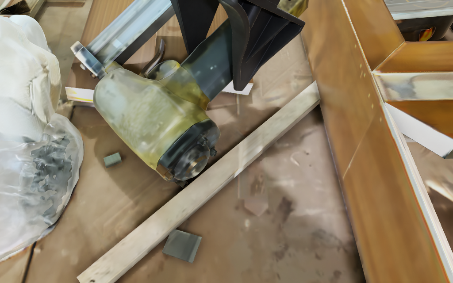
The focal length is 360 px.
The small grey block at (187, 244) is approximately 0.027 m in width.
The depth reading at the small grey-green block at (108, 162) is 0.342 m.
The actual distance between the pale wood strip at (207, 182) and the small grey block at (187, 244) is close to 0.058 m.
